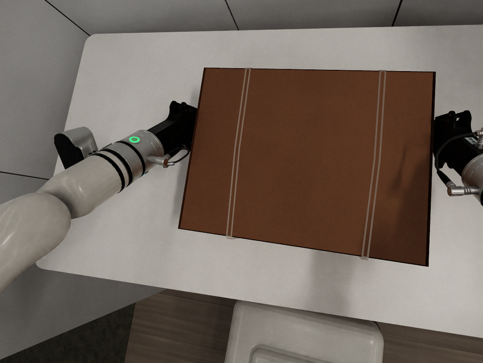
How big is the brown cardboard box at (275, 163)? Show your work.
Physical size ≈ 37.6 cm
Endpoints: (189, 160), (432, 169)
Apparent size = √((432 − 189)² + (169 − 160)²) = 243 px
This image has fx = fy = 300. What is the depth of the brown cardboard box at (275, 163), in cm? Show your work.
Distance from the camera = focal length × physical size ÷ apparent size = 300 × 37.6 ÷ 243 = 46.4 cm
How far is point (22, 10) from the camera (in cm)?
64.8
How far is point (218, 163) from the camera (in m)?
0.500
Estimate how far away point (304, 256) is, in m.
0.588
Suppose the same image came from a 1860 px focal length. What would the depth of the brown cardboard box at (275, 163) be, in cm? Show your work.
Distance from the camera = focal length × physical size ÷ apparent size = 1860 × 37.6 ÷ 243 = 287.8 cm
